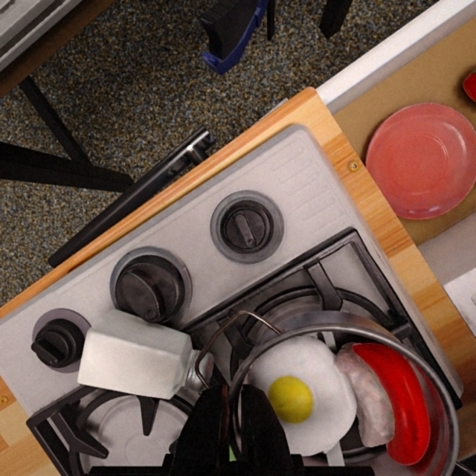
Would you say the black stove knob at (158, 277) is wider than 3 centimetres? (yes/no)

Yes.

If I'm looking through this camera, how far away is the white shaker bottle at (153, 367)? A rough figure will do. Tell me briefly.

Depth: 17 centimetres.

